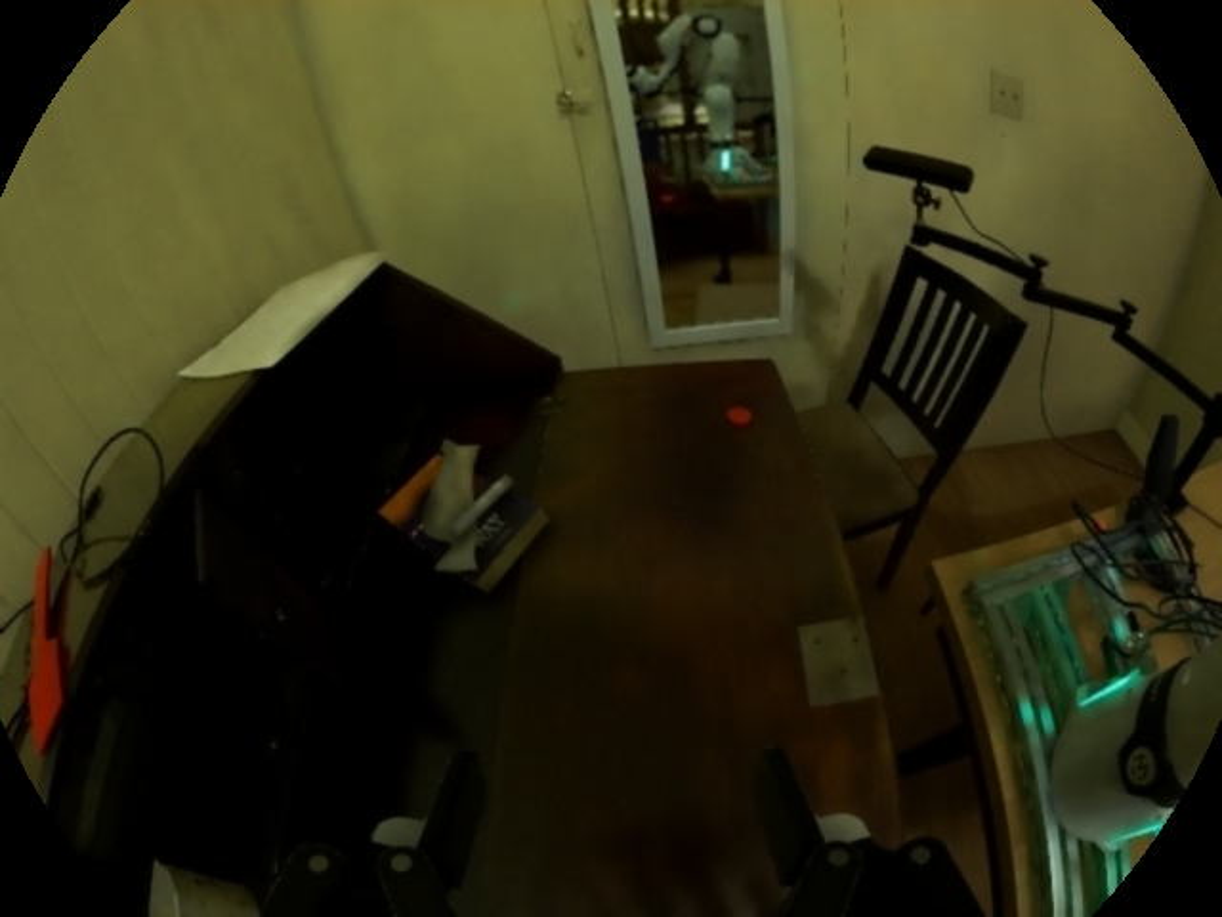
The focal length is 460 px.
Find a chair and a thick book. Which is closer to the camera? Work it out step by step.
Chair: pixel (860, 457), depth ≈ 90.0 cm
Thick book: pixel (491, 553), depth ≈ 44.0 cm
Comparison: 44.0 < 90.0
Closer: thick book
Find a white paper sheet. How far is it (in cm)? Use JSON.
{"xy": [270, 342], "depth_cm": 40.2}
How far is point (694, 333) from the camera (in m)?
1.122
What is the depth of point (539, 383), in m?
0.691
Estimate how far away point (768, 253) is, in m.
0.961
